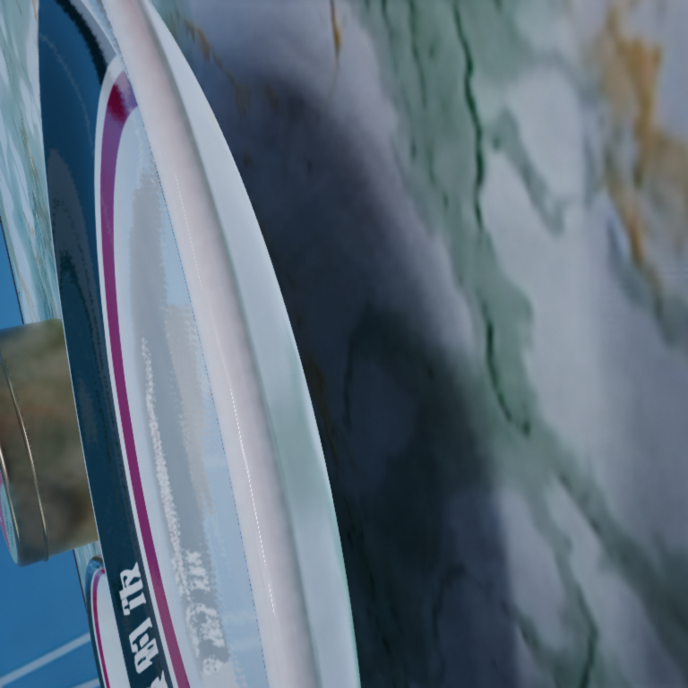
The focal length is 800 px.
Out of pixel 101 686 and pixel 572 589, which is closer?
pixel 572 589

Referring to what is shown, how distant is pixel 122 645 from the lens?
0.210 m

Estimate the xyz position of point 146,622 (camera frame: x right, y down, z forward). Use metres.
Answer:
(-0.051, 0.071, 0.206)

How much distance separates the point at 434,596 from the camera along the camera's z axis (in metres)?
0.125

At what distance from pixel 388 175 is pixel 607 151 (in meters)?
0.038

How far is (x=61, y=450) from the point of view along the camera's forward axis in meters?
0.298

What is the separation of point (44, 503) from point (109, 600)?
1.79 inches

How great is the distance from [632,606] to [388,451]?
48 mm

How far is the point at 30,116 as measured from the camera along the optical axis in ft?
1.004

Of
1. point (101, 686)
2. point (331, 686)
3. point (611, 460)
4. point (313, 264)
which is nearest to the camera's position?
point (331, 686)

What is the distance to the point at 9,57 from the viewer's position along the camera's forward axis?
1.037 feet

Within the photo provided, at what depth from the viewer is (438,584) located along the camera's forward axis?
0.124 metres

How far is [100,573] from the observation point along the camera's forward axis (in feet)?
0.945

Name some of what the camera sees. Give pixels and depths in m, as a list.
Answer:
- white plate (270, 557): 0.058 m

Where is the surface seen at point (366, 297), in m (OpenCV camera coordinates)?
(0.004, -0.007, 0.123)

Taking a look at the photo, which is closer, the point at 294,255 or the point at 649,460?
the point at 649,460

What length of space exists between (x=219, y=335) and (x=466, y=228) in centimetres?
4.8

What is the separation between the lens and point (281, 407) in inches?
2.57
